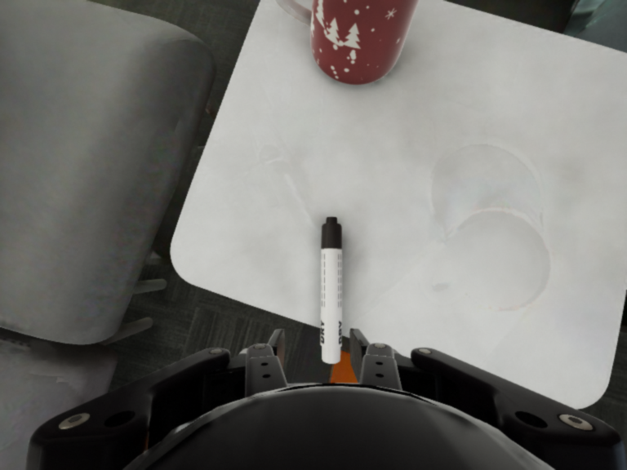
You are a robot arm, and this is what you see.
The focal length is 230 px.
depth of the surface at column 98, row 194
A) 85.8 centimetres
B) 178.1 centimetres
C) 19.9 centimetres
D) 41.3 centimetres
D) 41.3 centimetres
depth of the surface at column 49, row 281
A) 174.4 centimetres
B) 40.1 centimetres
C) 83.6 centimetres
B) 40.1 centimetres
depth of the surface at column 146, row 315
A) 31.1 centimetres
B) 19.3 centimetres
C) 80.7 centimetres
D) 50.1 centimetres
C) 80.7 centimetres
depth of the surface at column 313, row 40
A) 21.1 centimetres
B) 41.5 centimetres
A) 21.1 centimetres
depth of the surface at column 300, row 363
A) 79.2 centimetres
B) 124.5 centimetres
A) 79.2 centimetres
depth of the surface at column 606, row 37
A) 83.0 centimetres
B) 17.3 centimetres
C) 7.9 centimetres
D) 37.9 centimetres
A) 83.0 centimetres
